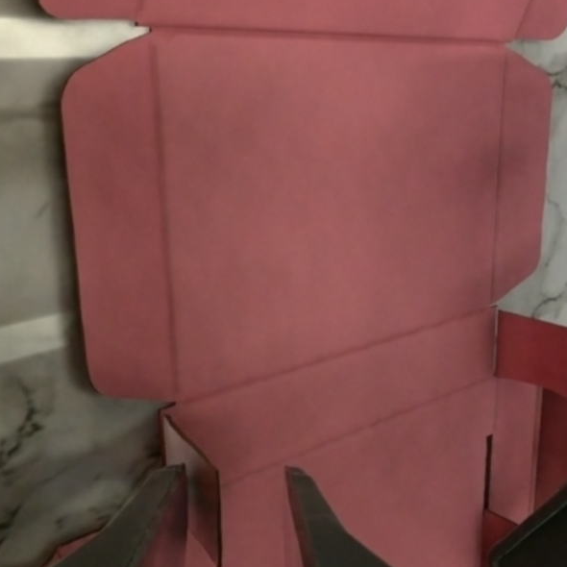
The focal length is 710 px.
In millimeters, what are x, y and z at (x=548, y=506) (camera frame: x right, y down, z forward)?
(79, 66, 212)

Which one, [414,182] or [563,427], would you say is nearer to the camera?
[414,182]

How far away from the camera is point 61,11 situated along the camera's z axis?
0.406ft

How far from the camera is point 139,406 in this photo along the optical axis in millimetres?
156

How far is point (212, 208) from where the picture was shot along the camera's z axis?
0.511ft

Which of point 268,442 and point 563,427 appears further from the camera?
point 563,427

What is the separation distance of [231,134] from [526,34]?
10.8 cm

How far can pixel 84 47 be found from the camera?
13.4cm

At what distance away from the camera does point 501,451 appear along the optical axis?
9.75 inches

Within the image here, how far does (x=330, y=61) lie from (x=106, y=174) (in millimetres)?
64

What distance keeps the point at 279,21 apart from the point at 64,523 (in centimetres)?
11.7

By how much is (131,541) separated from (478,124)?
0.16 metres

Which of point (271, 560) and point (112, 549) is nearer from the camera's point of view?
point (112, 549)

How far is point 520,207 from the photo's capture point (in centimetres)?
22.6

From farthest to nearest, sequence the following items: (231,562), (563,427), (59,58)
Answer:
(563,427)
(231,562)
(59,58)

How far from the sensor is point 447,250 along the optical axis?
0.21m

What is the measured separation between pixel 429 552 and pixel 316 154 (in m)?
0.14

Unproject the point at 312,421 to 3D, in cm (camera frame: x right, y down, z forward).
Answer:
(0.8, 3.6, 18.7)

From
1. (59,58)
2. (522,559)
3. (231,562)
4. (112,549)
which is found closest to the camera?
(112,549)

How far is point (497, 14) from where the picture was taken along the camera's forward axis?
0.653 ft

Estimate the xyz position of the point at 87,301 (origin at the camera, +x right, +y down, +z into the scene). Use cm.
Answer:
(-3.8, 0.3, 13.6)

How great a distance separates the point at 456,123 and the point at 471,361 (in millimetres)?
75

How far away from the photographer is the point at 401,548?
221 millimetres
